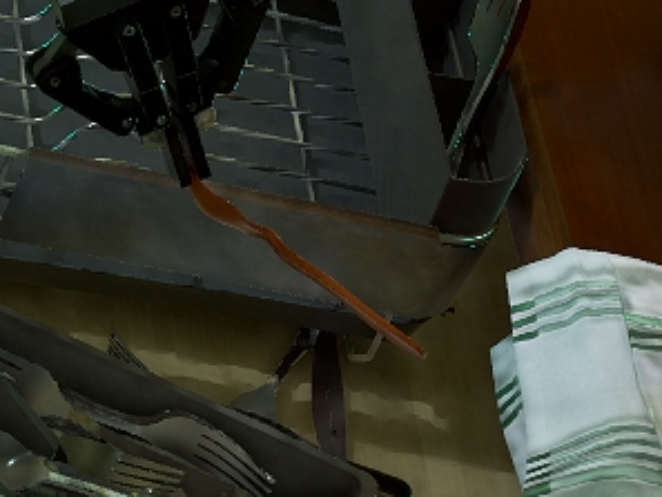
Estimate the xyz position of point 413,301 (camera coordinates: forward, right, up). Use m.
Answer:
(2.050, 0.047, -0.031)

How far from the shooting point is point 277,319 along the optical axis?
2.069m

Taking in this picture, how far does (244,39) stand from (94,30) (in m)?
0.080

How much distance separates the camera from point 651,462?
1.870 meters

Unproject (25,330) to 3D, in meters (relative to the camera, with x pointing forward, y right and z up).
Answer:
(1.952, -0.167, -0.045)

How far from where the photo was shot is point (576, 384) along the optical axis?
1923 millimetres

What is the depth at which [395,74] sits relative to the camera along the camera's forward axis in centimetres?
211.6

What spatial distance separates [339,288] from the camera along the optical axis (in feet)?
5.953

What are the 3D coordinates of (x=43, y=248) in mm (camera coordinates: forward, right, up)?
(2046, -165, 0)

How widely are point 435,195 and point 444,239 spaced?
0.026 meters

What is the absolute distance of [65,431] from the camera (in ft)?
6.381

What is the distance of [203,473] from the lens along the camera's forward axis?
1.938 meters

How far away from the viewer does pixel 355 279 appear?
203.1 cm

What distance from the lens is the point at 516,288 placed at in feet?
6.513
